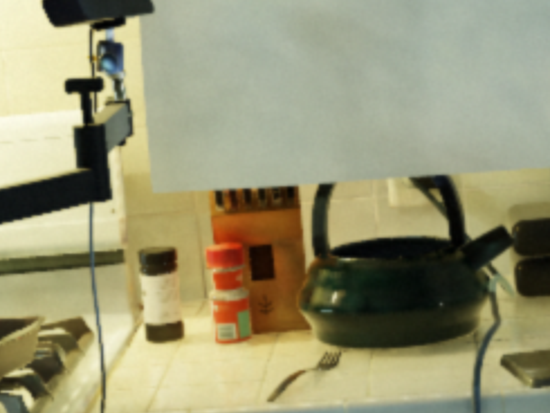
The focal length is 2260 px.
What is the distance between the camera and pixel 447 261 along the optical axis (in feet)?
8.047

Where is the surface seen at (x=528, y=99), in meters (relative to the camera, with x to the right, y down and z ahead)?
(0.272, -0.115, 2.441)

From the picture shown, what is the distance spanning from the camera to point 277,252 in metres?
2.587

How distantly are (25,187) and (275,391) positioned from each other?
1.719ft

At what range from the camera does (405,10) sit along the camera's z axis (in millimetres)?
2436

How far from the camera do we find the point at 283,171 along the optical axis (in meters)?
2.460

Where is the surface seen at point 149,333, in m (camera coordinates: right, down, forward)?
(-0.145, 0.146, 2.602)

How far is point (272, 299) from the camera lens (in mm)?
2595

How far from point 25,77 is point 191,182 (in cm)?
43.5

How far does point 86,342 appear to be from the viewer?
8.641 feet

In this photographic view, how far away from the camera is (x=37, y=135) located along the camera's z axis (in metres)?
2.720

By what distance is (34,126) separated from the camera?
272.2 centimetres
